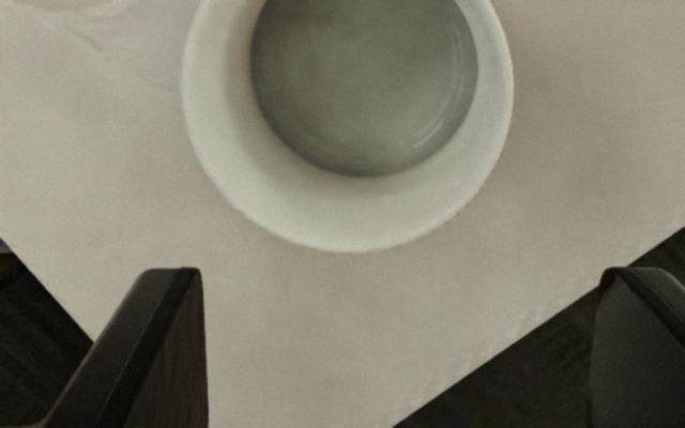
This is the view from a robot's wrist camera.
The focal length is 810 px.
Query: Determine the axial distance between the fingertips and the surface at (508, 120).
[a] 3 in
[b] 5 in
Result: [b]
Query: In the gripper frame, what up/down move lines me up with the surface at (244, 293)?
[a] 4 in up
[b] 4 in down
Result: [b]
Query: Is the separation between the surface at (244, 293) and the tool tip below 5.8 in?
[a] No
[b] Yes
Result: [a]
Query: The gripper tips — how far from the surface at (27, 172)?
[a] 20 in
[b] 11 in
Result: [b]
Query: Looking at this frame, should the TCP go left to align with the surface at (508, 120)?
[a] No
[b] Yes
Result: [a]
